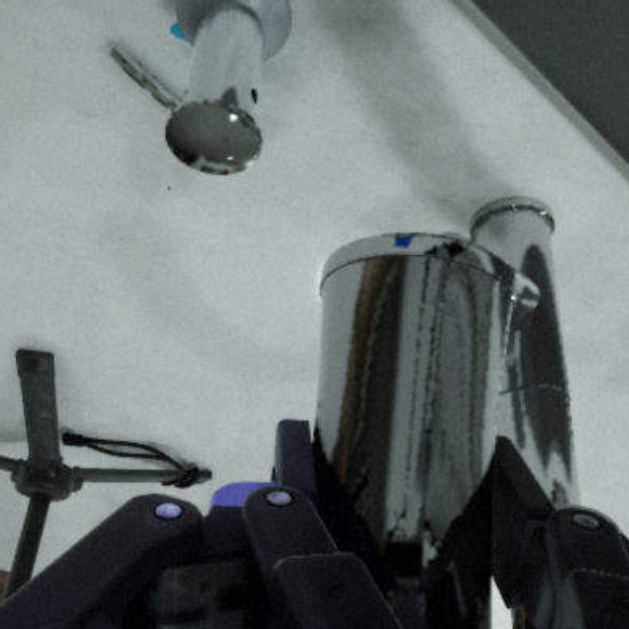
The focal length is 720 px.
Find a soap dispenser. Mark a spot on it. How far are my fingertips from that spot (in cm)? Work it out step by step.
Where the fingertips would meet: at (386, 461), depth ≈ 17.0 cm
Soap dispenser: at (214, 134), depth ≈ 27.2 cm
Forward = object depth - fingertip depth = 27.2 - 17.0 = 10.2 cm
Right of the fingertips ≈ -5.3 cm
Down from the fingertips ≈ -10.6 cm
Distance = √(forward² + right² + down²) = √(10.2² + (-5.3)² + (-10.6)²) = 15.6 cm
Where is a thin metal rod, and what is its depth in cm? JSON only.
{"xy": [115, 51], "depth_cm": 33.3}
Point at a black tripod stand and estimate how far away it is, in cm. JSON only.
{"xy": [51, 483], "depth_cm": 68.2}
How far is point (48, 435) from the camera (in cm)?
65.9
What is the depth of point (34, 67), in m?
0.35
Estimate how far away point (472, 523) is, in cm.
13.7
